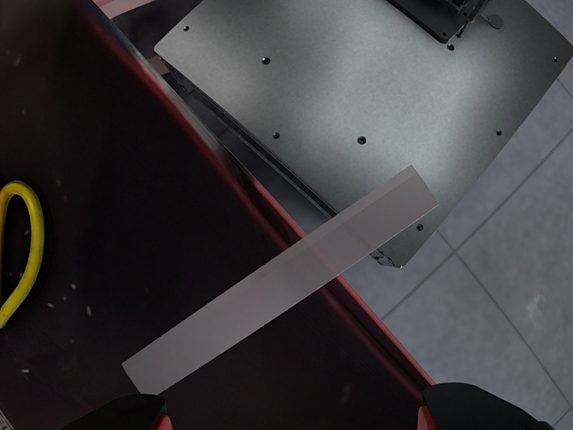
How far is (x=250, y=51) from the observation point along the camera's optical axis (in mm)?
599

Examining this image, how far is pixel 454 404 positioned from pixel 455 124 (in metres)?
0.515

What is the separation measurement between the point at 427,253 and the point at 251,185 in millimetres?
814

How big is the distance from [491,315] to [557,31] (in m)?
0.683

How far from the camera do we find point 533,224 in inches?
37.22

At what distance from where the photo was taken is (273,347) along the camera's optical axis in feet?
0.741

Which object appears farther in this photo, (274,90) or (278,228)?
(274,90)

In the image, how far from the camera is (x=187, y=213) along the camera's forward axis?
0.235 metres

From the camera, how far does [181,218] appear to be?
0.235 m

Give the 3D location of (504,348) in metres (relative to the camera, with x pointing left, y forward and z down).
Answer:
(-0.560, 0.920, 0.333)

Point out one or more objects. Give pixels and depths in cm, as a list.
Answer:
- translucent ruler (289, 279): 22.5 cm

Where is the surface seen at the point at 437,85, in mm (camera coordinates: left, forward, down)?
(-225, 577, -198)

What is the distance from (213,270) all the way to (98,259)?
0.249 feet

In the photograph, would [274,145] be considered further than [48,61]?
Yes

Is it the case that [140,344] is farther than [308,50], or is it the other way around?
[308,50]

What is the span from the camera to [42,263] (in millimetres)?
243

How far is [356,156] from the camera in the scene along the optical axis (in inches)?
22.58

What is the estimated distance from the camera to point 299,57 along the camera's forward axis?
59.3 centimetres
